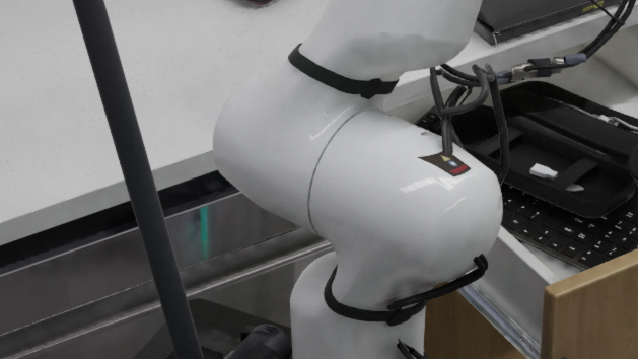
[INFO] the spot at pixel x=391, y=217 distance from viewpoint: 1.5 m
[INFO] the spot at pixel x=13, y=246 distance from viewpoint: 2.0 m
[INFO] the spot at pixel x=590, y=167 distance from viewpoint: 2.1 m
[INFO] the spot at pixel x=92, y=243 distance from viewpoint: 2.0 m
[INFO] the spot at pixel x=343, y=265 distance from viewpoint: 1.5 m
[INFO] the spot at pixel x=10, y=55 distance from viewpoint: 2.1 m
[INFO] the spot at pixel x=467, y=185 depth estimate: 1.4 m
[INFO] distance the spot at pixel x=10, y=55 to the spot at pixel x=590, y=167: 0.6 m
